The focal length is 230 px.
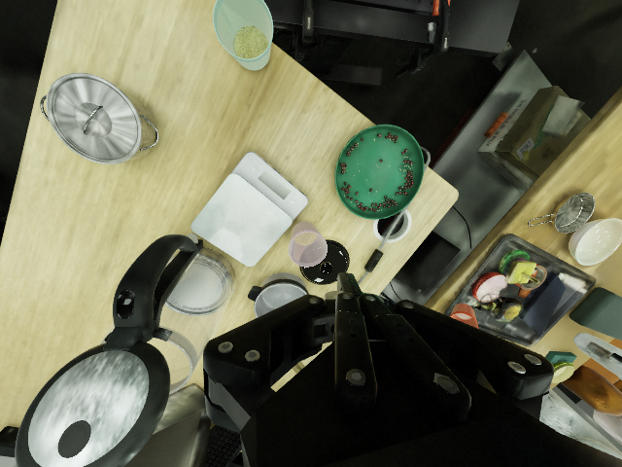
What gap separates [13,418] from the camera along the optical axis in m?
0.619

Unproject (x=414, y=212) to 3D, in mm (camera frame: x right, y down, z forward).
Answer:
(241, -48, 511)

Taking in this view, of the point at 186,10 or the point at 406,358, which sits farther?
the point at 186,10

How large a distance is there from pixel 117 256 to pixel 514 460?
2.039 ft

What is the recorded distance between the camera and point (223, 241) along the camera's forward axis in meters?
0.463

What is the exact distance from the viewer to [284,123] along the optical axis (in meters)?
0.417

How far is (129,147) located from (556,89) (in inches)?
61.37

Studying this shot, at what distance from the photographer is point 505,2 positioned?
44.1 cm

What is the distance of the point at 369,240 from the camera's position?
0.526 m

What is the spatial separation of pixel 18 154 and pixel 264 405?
1721 millimetres

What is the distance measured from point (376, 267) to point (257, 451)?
53.7 cm

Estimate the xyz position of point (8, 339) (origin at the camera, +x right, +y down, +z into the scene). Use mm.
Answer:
(-675, 237, 529)

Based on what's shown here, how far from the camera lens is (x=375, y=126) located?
1.358 feet

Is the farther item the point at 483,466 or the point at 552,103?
the point at 552,103

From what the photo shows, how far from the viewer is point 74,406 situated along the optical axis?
0.730 ft

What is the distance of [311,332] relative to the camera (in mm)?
112

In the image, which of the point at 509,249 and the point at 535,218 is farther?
the point at 509,249
